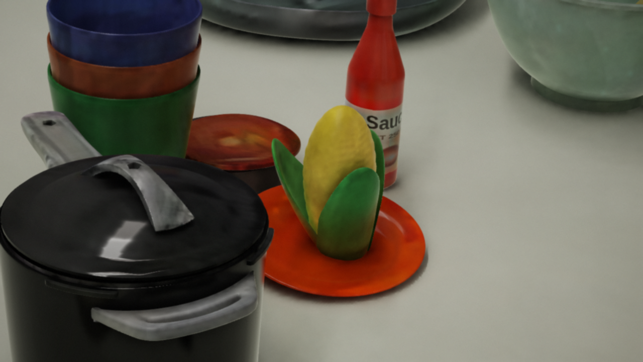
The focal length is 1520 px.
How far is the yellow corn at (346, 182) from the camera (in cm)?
77.5
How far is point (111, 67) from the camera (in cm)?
73.9
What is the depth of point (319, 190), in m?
0.75
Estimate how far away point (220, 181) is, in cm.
66.7
